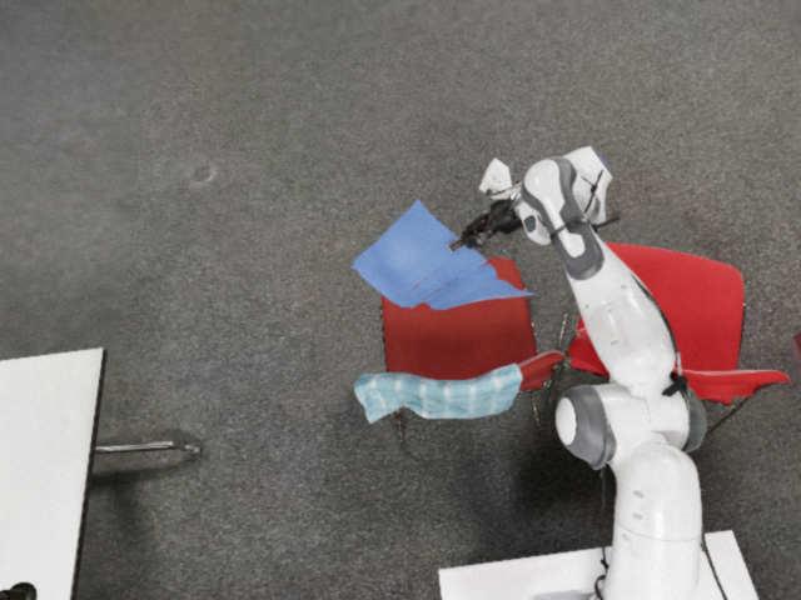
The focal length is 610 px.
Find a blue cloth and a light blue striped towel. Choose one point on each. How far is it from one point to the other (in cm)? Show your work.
Blue cloth: at (419, 230), depth ≈ 130.1 cm
Light blue striped towel: at (399, 393), depth ≈ 142.6 cm
Offset in the image plane ≈ 37.1 cm
Depth offset = 142.6 - 130.1 = 12.5 cm
Straight-line distance = √(offset in the image plane² + depth offset²) = √(37.1² + 12.5²) = 39.1 cm
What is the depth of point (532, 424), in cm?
209.6
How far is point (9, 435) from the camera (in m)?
1.49
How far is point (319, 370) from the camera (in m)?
2.27
